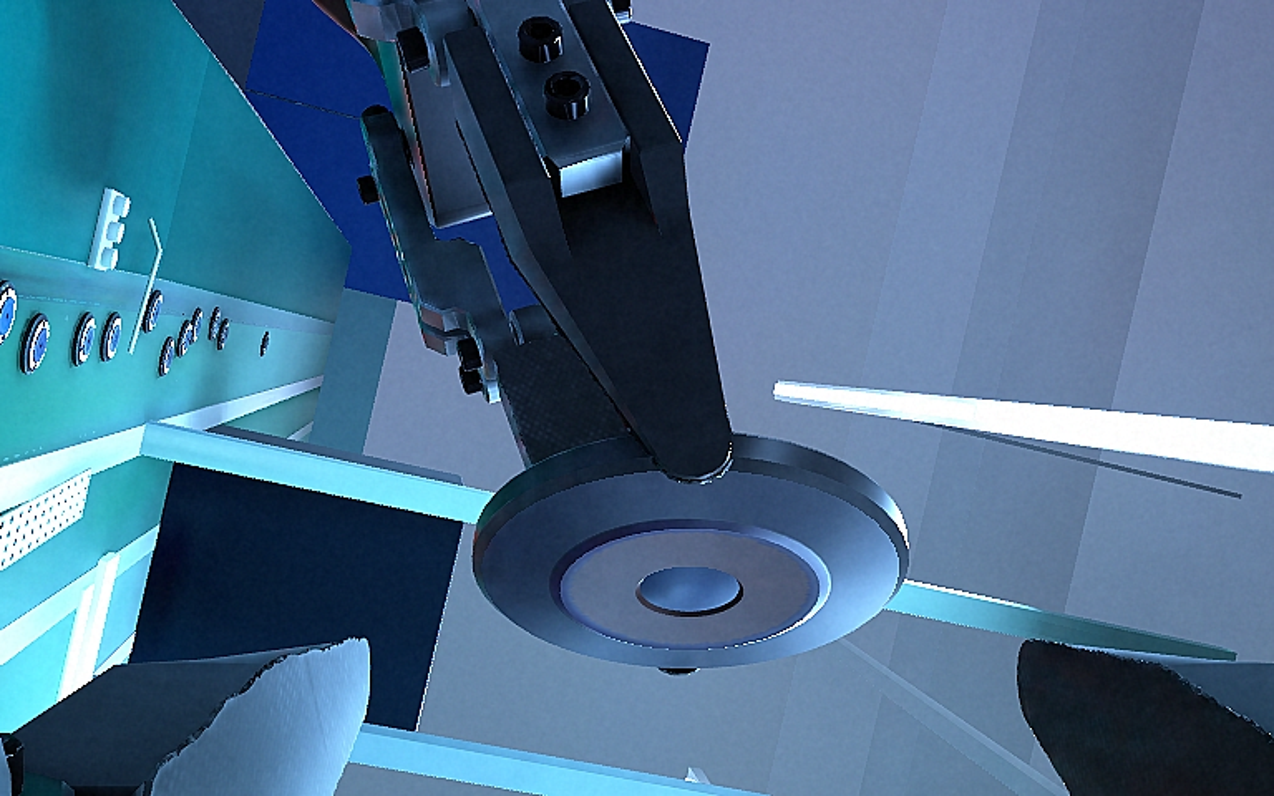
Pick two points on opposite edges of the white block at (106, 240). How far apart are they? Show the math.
Actual size ≈ 7.2 cm
Endpoints: (100, 270), (117, 192)
Size in pixels = √((117 − 100)² + (270 − 192)²) = 80 px
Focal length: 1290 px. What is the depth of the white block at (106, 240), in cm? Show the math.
Depth = focal length × actual size / size in pixels = 1290 × 7.2 / 80 = 116.1 cm
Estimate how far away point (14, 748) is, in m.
0.066
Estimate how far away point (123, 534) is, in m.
1.591
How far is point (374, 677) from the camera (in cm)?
188.5
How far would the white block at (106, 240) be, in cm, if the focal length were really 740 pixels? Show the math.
Depth = focal length × actual size / size in pixels = 740 × 7.2 / 80 = 66.6 cm
